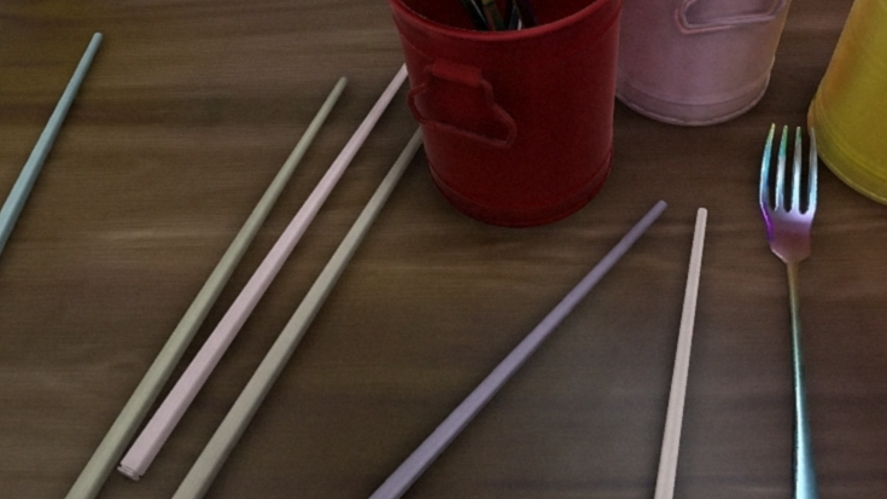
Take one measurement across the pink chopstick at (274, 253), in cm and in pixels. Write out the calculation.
True size ≈ 17.8 cm
Endpoints: (127, 475), (368, 113)
Size in the image = √((368 - 127)² + (475 - 113)²) = 435 px
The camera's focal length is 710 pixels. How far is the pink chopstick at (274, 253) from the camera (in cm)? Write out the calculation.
Distance from the camera = focal length × true size / size in the image = 710 × 17.8 / 435 = 29.1 cm
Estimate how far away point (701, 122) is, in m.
0.342
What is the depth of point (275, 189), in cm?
32.6
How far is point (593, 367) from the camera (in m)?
0.272
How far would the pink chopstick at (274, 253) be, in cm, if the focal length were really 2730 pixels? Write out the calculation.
Distance from the camera = focal length × true size / size in the image = 2730 × 17.8 / 435 = 111.7 cm
